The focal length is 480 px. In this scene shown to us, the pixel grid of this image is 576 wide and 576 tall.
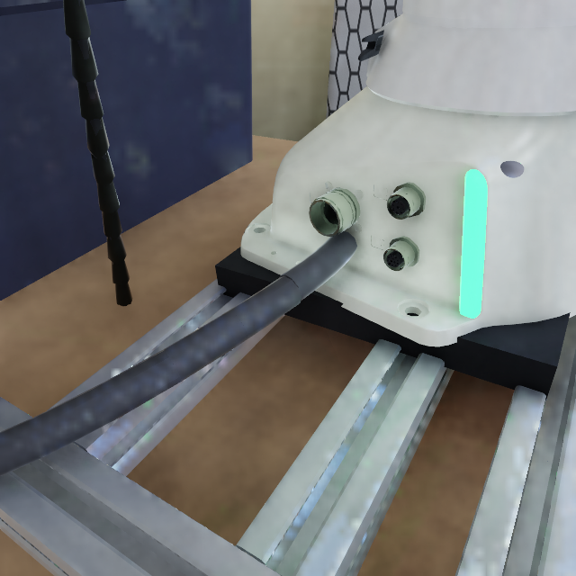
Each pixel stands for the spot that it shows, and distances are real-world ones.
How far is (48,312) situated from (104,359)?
8.4cm

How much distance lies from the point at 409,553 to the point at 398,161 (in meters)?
0.180

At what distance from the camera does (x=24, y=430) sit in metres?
0.196

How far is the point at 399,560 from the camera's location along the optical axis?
0.688 ft

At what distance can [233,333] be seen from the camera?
0.226 meters

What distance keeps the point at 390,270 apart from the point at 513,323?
6.9 cm

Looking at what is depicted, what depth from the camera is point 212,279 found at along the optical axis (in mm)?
402

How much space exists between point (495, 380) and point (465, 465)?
46 mm

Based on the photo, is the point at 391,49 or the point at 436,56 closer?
the point at 436,56

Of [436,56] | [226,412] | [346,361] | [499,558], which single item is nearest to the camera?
[499,558]

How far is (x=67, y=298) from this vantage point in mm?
390

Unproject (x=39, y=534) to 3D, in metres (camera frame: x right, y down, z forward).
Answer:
(-0.097, 0.096, 0.188)

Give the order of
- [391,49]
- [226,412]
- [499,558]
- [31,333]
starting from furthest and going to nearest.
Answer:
1. [31,333]
2. [226,412]
3. [391,49]
4. [499,558]

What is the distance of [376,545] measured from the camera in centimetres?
21.5

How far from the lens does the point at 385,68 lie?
0.240 metres

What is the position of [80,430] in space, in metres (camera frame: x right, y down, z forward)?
(-0.086, 0.059, 0.200)

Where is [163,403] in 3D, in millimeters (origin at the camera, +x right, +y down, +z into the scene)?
(-71, 66, 274)

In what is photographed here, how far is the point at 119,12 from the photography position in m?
0.397

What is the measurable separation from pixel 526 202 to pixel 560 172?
2.0 centimetres

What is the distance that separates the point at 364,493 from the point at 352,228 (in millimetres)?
142

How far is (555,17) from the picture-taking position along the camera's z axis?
0.611 ft

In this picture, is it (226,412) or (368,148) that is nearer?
(368,148)
